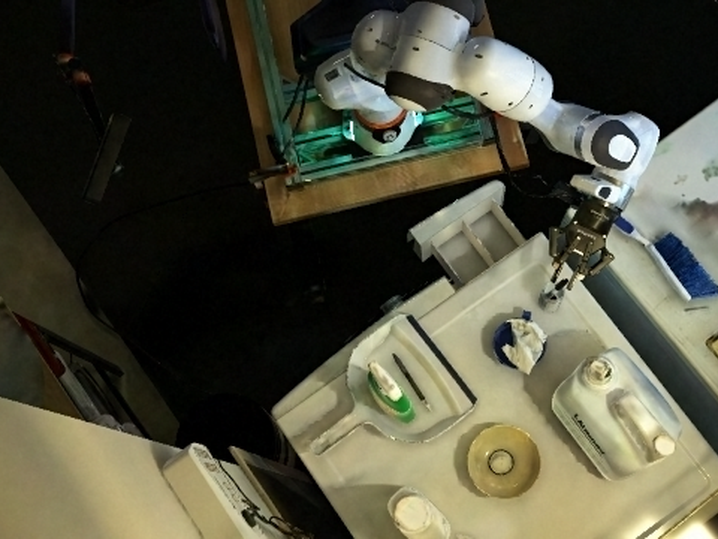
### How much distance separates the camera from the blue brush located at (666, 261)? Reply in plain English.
In camera coordinates, the blue brush located at (666, 261) has a depth of 7.3 ft.

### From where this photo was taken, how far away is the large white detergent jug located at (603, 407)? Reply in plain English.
The large white detergent jug located at (603, 407) appears at a camera distance of 6.3 ft.

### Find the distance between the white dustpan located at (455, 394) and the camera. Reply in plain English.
The estimated depth of the white dustpan located at (455, 394) from the camera is 6.9 ft.

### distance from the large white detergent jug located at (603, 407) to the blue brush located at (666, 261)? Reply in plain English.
The estimated distance from the blue brush located at (666, 261) to the large white detergent jug located at (603, 407) is 1.5 ft.

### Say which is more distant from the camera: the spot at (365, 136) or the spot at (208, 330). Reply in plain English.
Between the spot at (365, 136) and the spot at (208, 330), the greater distance from the camera belongs to the spot at (208, 330).

